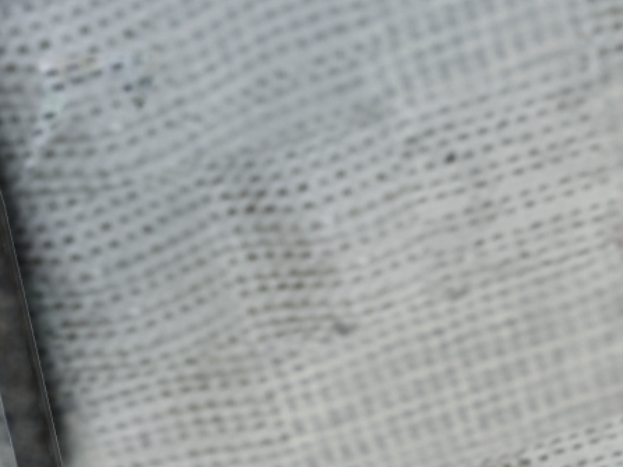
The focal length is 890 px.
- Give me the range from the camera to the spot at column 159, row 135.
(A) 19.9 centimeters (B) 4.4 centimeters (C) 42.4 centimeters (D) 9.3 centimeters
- A
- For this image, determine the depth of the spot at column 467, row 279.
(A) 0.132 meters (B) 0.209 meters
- B
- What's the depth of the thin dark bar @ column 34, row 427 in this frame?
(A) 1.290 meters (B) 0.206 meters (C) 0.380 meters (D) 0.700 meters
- B
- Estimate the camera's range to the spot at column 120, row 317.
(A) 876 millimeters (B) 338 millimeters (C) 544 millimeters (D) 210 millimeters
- D
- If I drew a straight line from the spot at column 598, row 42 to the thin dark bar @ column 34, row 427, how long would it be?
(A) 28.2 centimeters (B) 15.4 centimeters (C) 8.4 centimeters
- B
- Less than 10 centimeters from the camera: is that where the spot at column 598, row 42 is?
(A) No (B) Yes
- A
